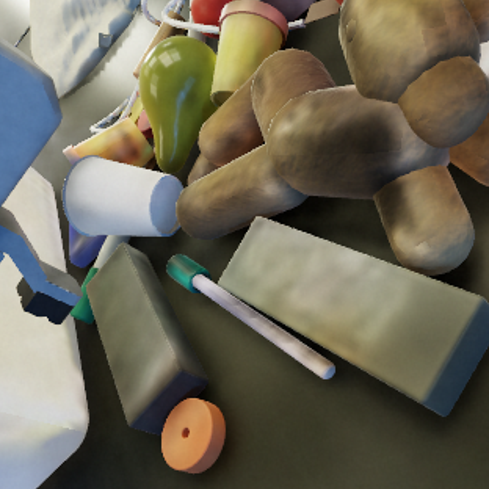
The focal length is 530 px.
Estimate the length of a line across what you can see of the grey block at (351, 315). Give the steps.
Physical size ≈ 4.2 cm
Edge pixels: (330, 352), (383, 261)
Size in the image = √((383 - 330)² + (352 - 261)²) = 105 px
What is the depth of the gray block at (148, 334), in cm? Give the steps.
Physical size ≈ 4.9 cm
Edge pixels: (106, 356), (178, 320)
Size in the image = √((178 - 106)² + (356 - 320)²) = 80 px
Depth = focal length · physical size / size in the image = 530 · 4.9 / 80 = 32.5 cm
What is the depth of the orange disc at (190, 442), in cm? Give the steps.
Physical size ≈ 3.5 cm
Edge pixels: (181, 471), (205, 401)
Size in the image = √((205 - 181)² + (471 - 401)²) = 74 px
Depth = focal length · physical size / size in the image = 530 · 3.5 / 74 = 25.1 cm
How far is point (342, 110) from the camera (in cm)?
21.9
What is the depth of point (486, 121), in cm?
19.7
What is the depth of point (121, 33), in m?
0.595
